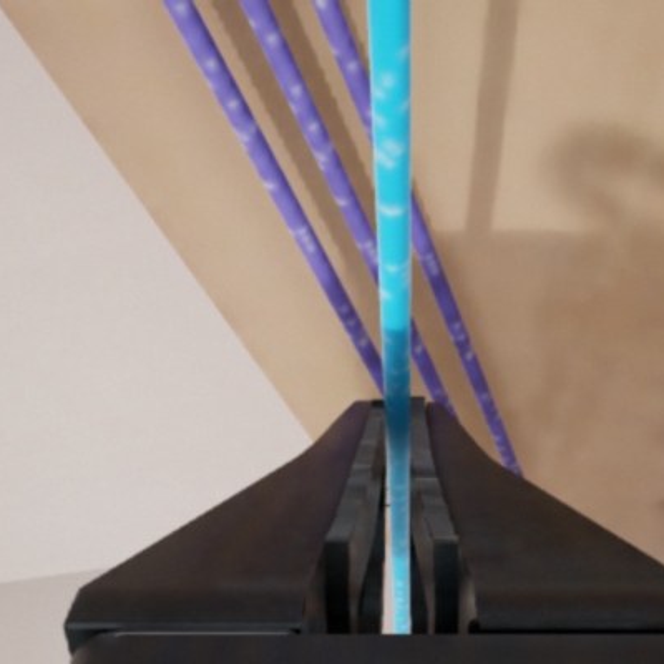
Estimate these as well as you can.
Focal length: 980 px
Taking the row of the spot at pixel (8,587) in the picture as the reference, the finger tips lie above it.
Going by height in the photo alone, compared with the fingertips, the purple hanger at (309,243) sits higher.
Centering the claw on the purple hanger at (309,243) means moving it 14 mm to the left and 28 mm up.
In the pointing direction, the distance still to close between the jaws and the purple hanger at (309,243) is 12 mm.
